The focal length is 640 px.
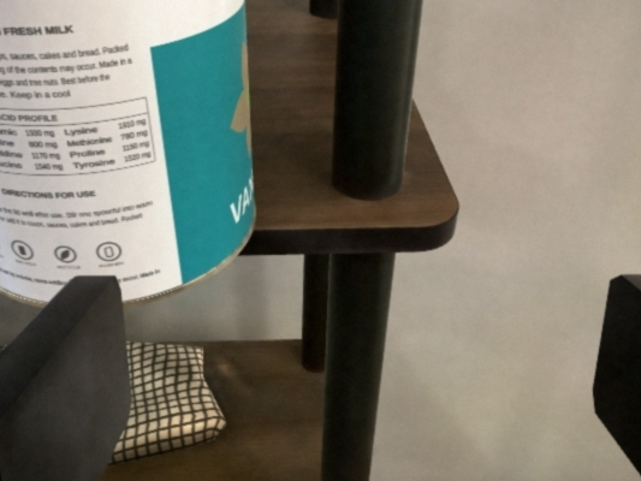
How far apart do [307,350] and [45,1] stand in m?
0.512

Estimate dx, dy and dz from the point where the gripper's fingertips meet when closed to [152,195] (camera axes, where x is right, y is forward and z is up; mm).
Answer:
(-54, 84, 26)

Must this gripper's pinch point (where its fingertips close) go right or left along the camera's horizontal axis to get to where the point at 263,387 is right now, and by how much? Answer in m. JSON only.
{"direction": "left", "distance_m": 0.061}

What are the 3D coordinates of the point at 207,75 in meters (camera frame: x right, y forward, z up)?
(-0.031, 0.176, 0.046)

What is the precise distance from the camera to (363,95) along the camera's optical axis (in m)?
0.228

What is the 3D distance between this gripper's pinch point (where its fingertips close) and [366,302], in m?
0.188

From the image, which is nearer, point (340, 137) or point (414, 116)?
point (340, 137)

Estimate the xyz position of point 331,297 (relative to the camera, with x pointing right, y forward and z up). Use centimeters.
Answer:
(0.5, 29.3, -2.6)

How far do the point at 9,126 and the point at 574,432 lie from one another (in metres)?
0.948

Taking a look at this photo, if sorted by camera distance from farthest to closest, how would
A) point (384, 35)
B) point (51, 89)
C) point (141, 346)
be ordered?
point (141, 346) → point (384, 35) → point (51, 89)

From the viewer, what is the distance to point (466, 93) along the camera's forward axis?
63.5 centimetres

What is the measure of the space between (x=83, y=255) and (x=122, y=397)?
0.351 feet

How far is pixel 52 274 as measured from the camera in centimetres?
18.9

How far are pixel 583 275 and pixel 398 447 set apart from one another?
370 mm

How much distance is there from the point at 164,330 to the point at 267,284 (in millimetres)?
147

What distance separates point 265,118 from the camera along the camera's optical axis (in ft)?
1.019

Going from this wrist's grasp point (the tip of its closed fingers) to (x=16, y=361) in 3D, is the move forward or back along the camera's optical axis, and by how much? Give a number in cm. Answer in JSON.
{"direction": "back", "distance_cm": 3.4}

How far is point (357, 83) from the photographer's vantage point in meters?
0.226

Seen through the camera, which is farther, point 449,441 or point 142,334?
point 449,441

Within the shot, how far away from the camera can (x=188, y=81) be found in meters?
0.171

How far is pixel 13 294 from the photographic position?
0.654 ft

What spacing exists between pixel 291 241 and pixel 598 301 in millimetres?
665

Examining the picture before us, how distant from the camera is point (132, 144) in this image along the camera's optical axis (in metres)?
0.170

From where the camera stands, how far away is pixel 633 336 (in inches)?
3.23

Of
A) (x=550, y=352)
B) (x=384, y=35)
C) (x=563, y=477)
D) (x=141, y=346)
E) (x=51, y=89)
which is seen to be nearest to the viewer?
(x=51, y=89)

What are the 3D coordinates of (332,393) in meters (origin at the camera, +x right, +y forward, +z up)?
(0.006, 0.326, -0.078)
